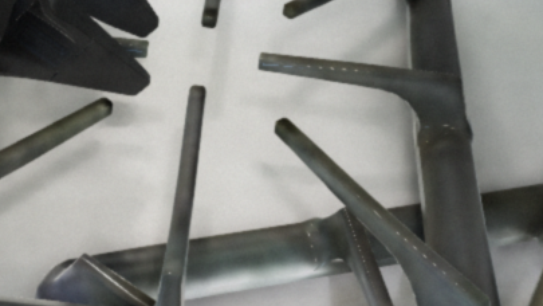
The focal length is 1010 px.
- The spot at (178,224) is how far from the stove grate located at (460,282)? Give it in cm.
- The distance is about 9.3cm.
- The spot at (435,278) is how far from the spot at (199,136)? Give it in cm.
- The distance is about 9.8cm.
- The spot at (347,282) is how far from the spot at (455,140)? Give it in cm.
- The distance is about 7.2cm.
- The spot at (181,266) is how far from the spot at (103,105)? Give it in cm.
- The distance is about 8.1cm.
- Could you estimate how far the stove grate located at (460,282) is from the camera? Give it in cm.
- About 32.9cm from the camera.
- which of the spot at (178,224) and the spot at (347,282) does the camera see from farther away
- The spot at (347,282) is deeper.
